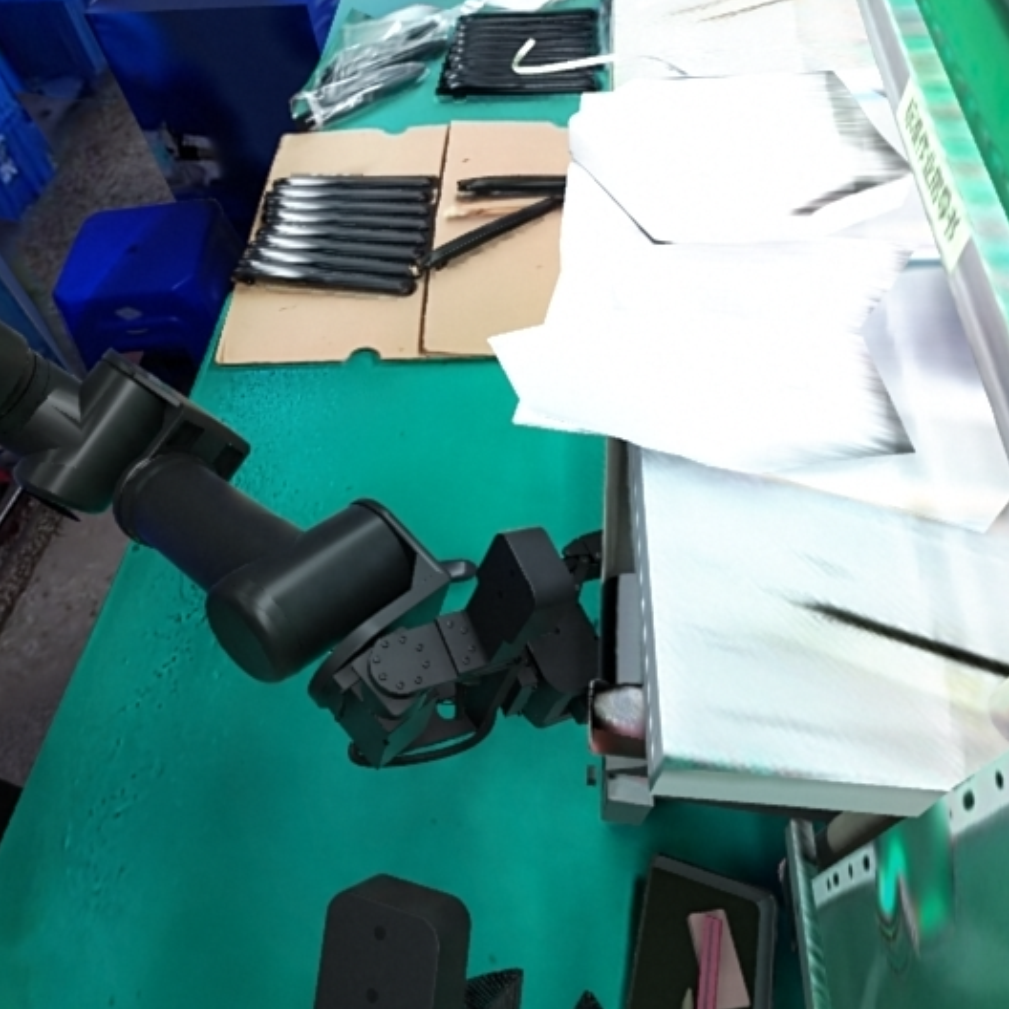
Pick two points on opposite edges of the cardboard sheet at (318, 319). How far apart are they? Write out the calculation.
True size ~ 25.3 cm
Opposite edges: (225, 323), (425, 315)
Size in the image = sqrt((425 - 225)**2 + (323 - 315)**2) = 200 px
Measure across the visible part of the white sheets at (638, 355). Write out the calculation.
True size ~ 18.3 cm
Opposite edges: (496, 355), (869, 355)
Size in the image = 869 - 496 = 373 px
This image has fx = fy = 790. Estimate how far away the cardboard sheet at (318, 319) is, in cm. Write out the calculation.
Depth = focal length * true size / size in the image = 790 * 25.3 / 200 = 99.9 cm
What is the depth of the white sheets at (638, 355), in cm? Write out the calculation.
Depth = focal length * true size / size in the image = 790 * 18.3 / 373 = 38.8 cm
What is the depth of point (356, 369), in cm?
92.6
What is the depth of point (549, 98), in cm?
122.4
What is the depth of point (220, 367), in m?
0.95
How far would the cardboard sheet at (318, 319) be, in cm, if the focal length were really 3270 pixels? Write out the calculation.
Depth = focal length * true size / size in the image = 3270 * 25.3 / 200 = 413.7 cm
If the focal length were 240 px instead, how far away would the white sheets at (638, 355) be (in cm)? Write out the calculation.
Depth = focal length * true size / size in the image = 240 * 18.3 / 373 = 11.8 cm
